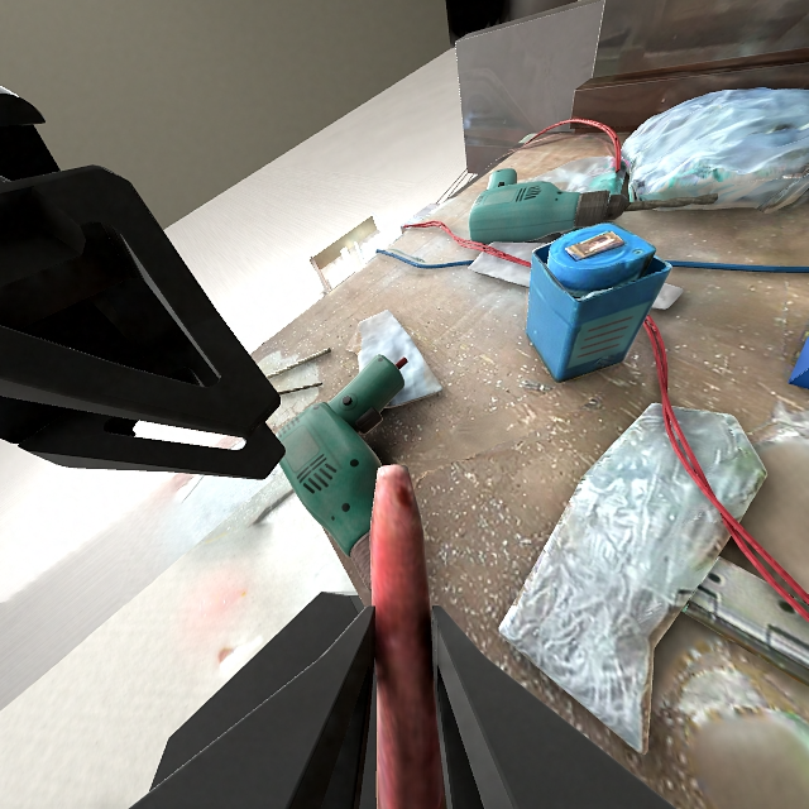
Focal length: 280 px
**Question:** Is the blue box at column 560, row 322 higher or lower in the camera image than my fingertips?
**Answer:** Higher.

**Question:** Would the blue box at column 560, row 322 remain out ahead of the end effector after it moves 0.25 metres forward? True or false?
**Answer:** False.

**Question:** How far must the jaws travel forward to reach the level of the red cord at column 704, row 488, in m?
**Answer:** Approximately 0.078 metres.

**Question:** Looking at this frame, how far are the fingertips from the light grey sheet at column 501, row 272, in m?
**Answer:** Approximately 0.373 metres.

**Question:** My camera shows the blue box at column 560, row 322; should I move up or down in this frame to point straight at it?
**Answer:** Up.

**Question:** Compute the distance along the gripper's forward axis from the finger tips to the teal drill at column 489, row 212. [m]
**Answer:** Approximately 0.275 metres.

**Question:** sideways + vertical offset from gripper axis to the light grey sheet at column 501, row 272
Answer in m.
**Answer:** Right by 0.122 metres, up by 0.235 metres.

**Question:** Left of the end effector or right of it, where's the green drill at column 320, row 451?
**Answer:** Left.

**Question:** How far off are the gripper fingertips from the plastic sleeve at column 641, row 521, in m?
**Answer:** Approximately 0.172 metres.

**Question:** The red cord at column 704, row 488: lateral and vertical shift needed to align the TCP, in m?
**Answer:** Right by 0.182 metres, up by 0.020 metres.

